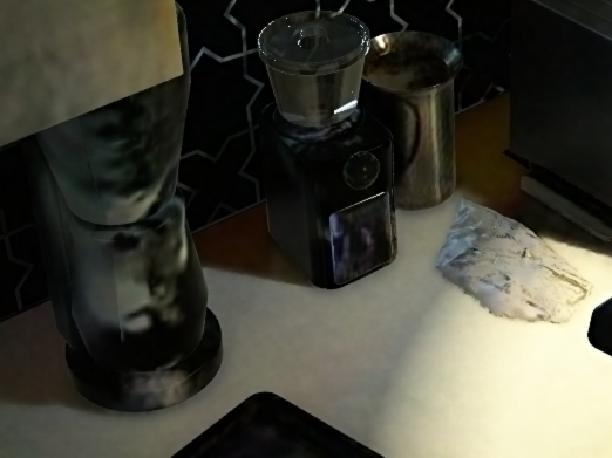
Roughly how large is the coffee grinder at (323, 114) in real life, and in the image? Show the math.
Actual size ≈ 31.4 cm
Endpoints: (315, 10), (339, 288)
Size in pixels = sqrt((339 - 315)^2 + (288 - 10)^2) = 279 px
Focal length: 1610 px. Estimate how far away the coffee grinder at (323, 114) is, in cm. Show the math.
Depth = focal length * actual size / size in pixels = 1610 * 31.4 / 279 = 181.2 cm
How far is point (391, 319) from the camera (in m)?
1.779
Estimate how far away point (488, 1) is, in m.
2.070
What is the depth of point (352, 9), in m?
1.933
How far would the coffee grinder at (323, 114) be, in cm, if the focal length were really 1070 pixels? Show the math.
Depth = focal length * actual size / size in pixels = 1070 * 31.4 / 279 = 120.4 cm
